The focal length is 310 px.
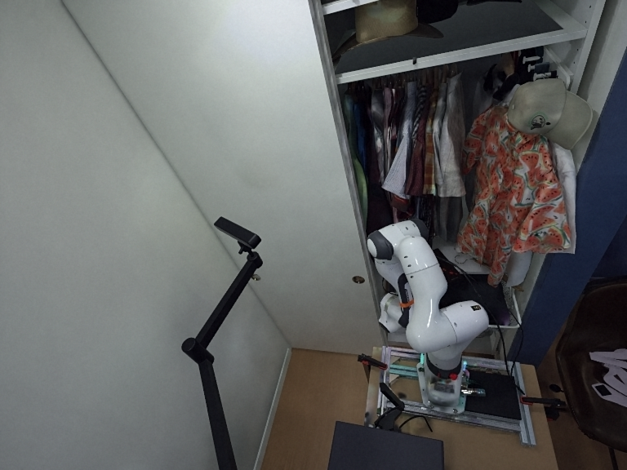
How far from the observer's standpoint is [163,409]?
4.034 feet

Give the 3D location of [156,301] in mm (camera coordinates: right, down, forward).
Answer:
(-610, 258, 1207)

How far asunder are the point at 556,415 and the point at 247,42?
1.583 meters

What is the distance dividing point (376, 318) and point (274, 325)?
735 millimetres

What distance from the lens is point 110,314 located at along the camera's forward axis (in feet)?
3.380

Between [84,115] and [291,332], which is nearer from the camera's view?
[84,115]

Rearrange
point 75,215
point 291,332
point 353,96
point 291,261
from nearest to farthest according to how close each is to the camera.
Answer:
1. point 75,215
2. point 353,96
3. point 291,261
4. point 291,332

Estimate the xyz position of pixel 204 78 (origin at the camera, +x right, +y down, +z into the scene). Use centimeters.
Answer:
(-34.5, -49.5, 98.5)

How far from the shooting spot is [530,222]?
3.301 ft

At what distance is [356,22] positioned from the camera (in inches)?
40.51

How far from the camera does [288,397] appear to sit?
7.102 ft

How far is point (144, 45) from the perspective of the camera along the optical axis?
0.949m

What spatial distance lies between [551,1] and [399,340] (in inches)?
75.29

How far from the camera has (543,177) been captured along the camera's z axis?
0.954 meters

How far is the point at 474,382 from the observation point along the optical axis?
113.2 cm

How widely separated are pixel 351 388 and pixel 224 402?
0.886 meters

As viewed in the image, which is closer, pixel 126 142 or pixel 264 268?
pixel 126 142
